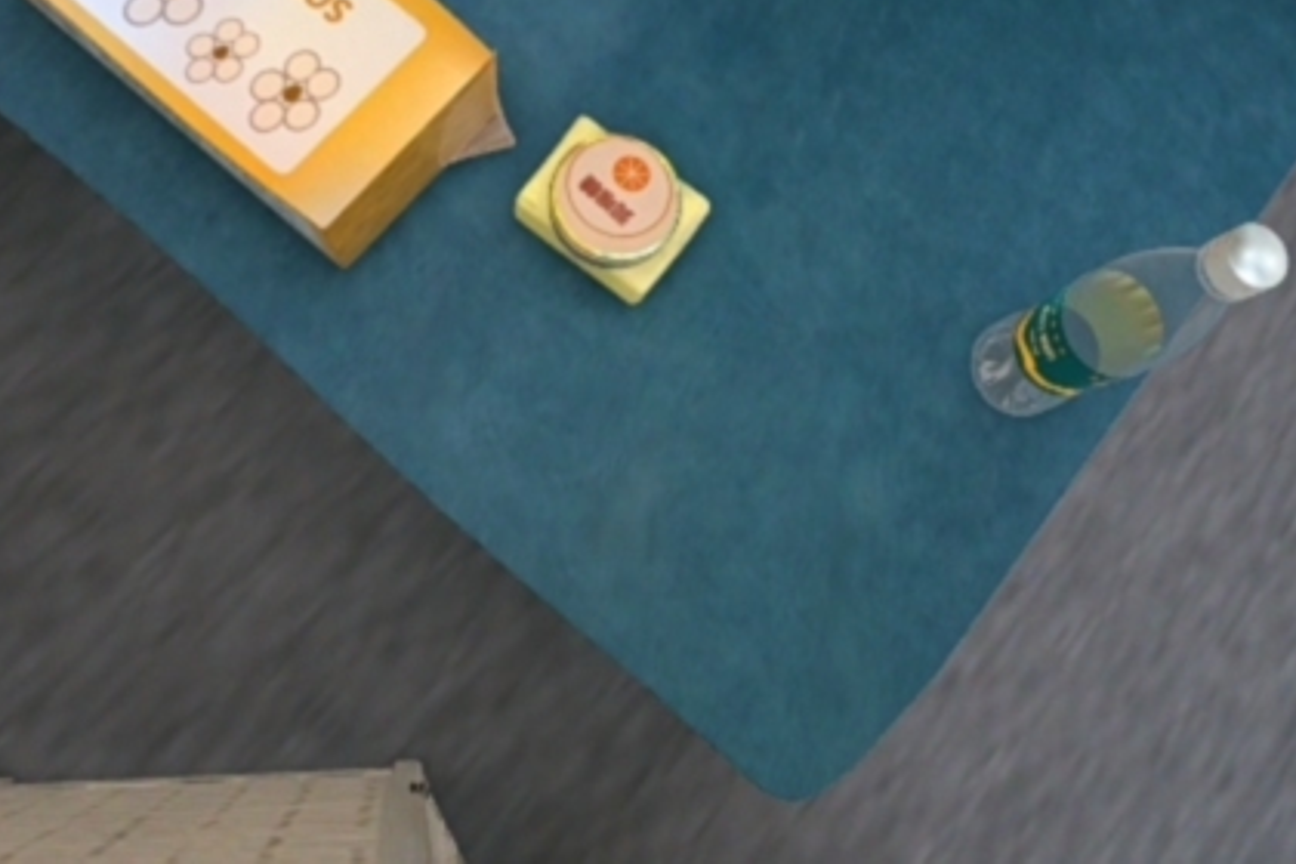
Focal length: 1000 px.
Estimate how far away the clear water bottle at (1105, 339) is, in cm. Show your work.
True size: about 5.8 cm
Endpoints: (1081, 278), (1122, 379)
Size in the image = sqrt((1122 - 1081)^2 + (379 - 278)^2) = 109 px
Distance from the camera = focal length * true size / size in the image = 1000 * 5.8 / 109 = 53.2 cm
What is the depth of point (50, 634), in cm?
117.8
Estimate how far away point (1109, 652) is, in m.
1.399
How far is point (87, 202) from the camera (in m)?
1.278
